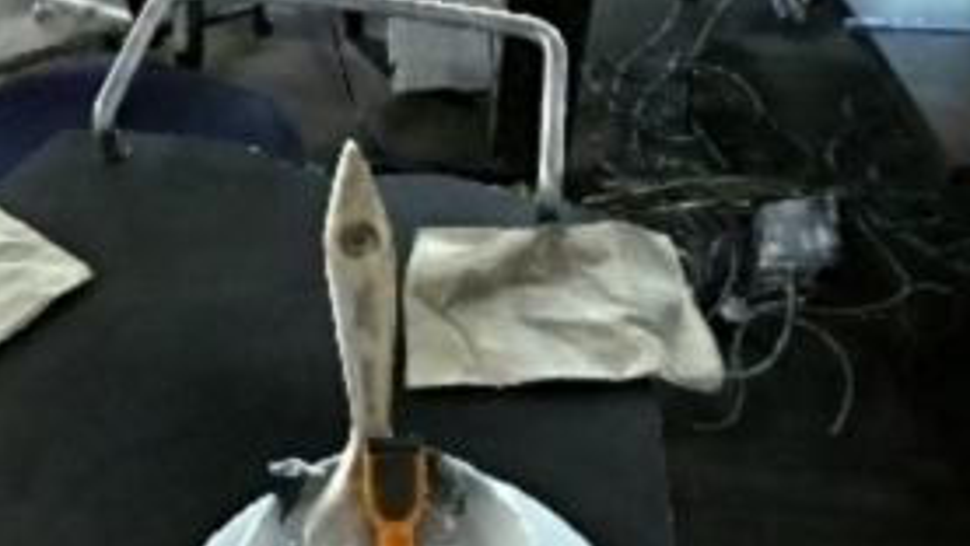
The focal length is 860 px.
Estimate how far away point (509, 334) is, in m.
0.441
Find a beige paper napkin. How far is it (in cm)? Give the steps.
Position in the image: (632, 313)
Endpoints: (403, 303), (696, 306)
Apparent size = √((696 - 403)² + (306 - 303)²) = 293 px
Real size ≈ 15.9 cm
Distance = focal length · real size / apparent size = 860 · 15.9 / 293 = 46.7 cm
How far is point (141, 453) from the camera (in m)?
0.393
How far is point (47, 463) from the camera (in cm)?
38.9
